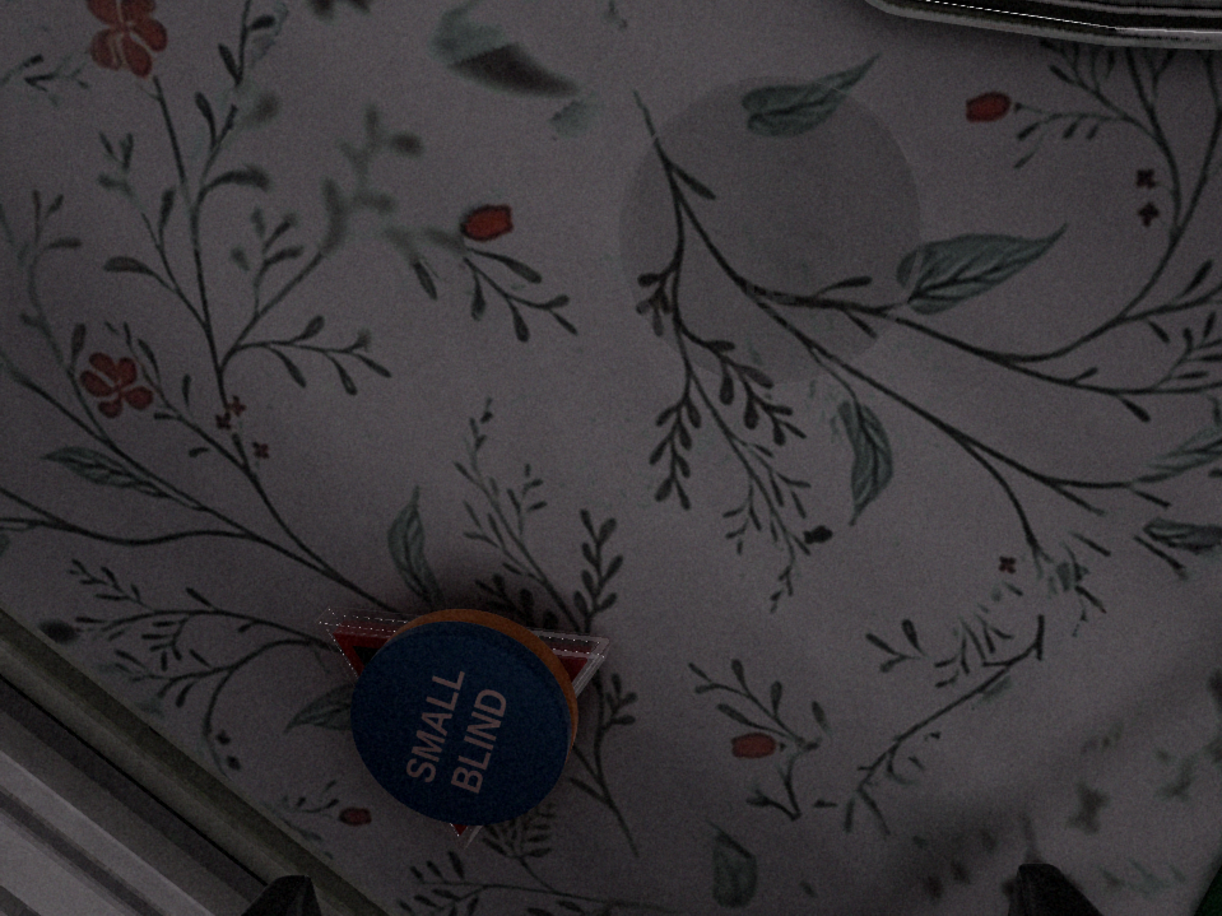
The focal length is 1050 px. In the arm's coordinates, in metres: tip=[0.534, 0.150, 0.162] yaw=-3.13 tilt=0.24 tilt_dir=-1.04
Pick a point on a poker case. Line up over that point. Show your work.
Poker case: pixel (1166, 12)
Spot straight below the gripper: (738, 459)
Error right in the picture ≈ 0.072 m
Error up in the picture ≈ 0.085 m
Picture right, in the arm's axes = (cos(yaw), sin(yaw)) = (cos(-3.13), sin(-3.13)) = (-1.000, -0.012)
Picture up, in the arm's axes = (-sin(yaw), cos(yaw)) = (0.012, -1.000)
Move = error right × picture right + error up × picture up = 0.072 × (-1.000, -0.012) + 0.085 × (0.012, -1.000) = (-0.071, -0.086) m
Goal = tip + move = (0.534, 0.150) + (-0.071, -0.086) = (0.463, 0.064) m
Distance to move = √((-0.071)² + (-0.086)²) = 0.112 m
Lined up to begin with (within 0.02 m)? 0.112 ≥ 0.02, so no
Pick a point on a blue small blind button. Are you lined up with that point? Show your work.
Blue small blind button: pixel (454, 729)
Spot straight below the gripper: (738, 459)
Error right in the picture ≈ -0.061 m
Error up in the picture ≈ -0.057 m
Picture right, in the arm's axes = (cos(yaw), sin(yaw)) = (cos(-3.13), sin(-3.13)) = (-1.000, -0.012)
Picture up, in the arm's axes = (-sin(yaw), cos(yaw)) = (0.012, -1.000)
Move = error right × picture right + error up × picture up = -0.061 × (-1.000, -0.012) + (-0.057) × (0.012, -1.000) = (0.060, 0.058) m
Goal = tip + move = (0.534, 0.150) + (0.060, 0.058) = (0.594, 0.208) m
Distance to move = √(0.060² + 0.058²) = 0.083 m
Lined up (within 0.02 m)? 0.083 ≥ 0.02, so no
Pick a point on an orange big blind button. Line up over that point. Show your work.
Orange big blind button: pixel (525, 641)
Spot straight below the gripper: (738, 459)
Error right in the picture ≈ -0.045 m
Error up in the picture ≈ -0.038 m
Picture right, in the arm's axes = (cos(yaw), sin(yaw)) = (cos(-3.13), sin(-3.13)) = (-1.000, -0.012)
Picture up, in the arm's axes = (-sin(yaw), cos(yaw)) = (0.012, -1.000)
Move = error right × picture right + error up × picture up = -0.045 × (-1.000, -0.012) + (-0.038) × (0.012, -1.000) = (0.045, 0.039) m
Goal = tip + move = (0.534, 0.150) + (0.045, 0.039) = (0.579, 0.189) m
Distance to move = √(0.045² + 0.039²) = 0.060 m
Lined up to begin with (within 0.02 m)? 0.060 ≥ 0.02, so no
